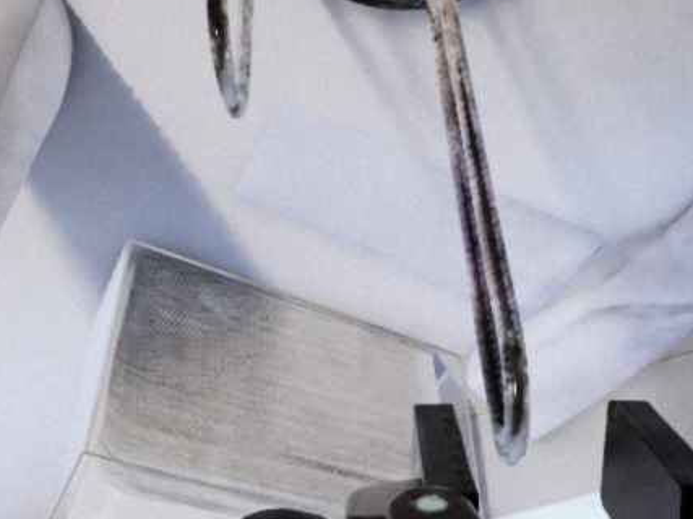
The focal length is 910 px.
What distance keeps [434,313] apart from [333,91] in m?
0.196

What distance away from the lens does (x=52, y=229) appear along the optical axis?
604 mm

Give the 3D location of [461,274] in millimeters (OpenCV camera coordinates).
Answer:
(81, 12, 632)

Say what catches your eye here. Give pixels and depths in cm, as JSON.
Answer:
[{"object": "flat white paper sheet", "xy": [393, 224], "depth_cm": 60.1}]

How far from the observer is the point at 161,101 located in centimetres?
54.1

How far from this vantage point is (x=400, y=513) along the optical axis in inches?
4.52

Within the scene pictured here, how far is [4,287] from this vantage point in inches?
25.16

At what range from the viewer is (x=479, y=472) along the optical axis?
2.288 ft

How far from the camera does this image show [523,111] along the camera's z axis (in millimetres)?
546

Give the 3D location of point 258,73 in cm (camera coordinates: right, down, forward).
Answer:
(-4.8, -10.2, 52.9)

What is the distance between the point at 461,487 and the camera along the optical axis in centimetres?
12.7

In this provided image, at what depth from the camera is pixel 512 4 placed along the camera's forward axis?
50.2 centimetres
